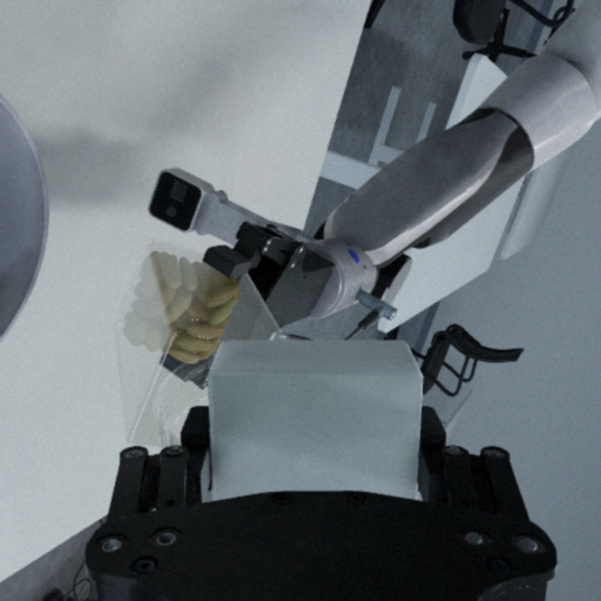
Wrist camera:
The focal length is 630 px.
closer to camera (the spot at (x=287, y=594) vs the spot at (x=355, y=215)): the spot at (x=287, y=594)
the spot at (x=438, y=578) depth (from camera): 11.2 centimetres
sensor-to-spot at (x=332, y=526) distance: 12.7 centimetres
the spot at (x=332, y=526) ↔ the spot at (x=238, y=249) distance: 22.5 centimetres
the spot at (x=487, y=448) z-depth: 16.5 centimetres
the spot at (x=287, y=440) distance from lens: 17.1 centimetres
